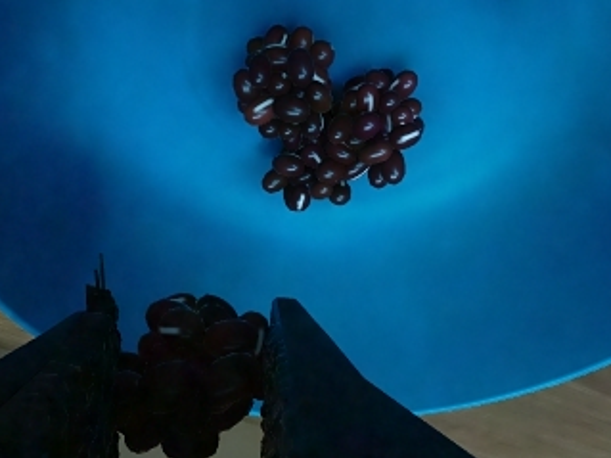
Query: Quick one: depth of the point at (320,349), in mm?
Result: Close to 77 mm.
Query: i need the depth for the point at (489,430)
Use mm.
Result: Estimated at 461 mm.
Query: distance from the point at (129,326) to the point at (391,393), in mm?
Result: The distance is about 79 mm.
Query: what depth is the point at (441,284) at
Use mm.
Result: 204 mm or so.
Query: How far does the point at (391,393) lie from the point of view of this shot, in mm?
Result: Approximately 194 mm.
Query: Estimate the camera's range to the point at (54,253). Use mm.
Result: Around 161 mm.
Query: I want to know how far the point at (54,253) is from the point at (489,430). Use mm.
Result: They're about 381 mm apart.
Query: distance from camera to the point at (351,127), in mm?
Result: 166 mm, roughly.
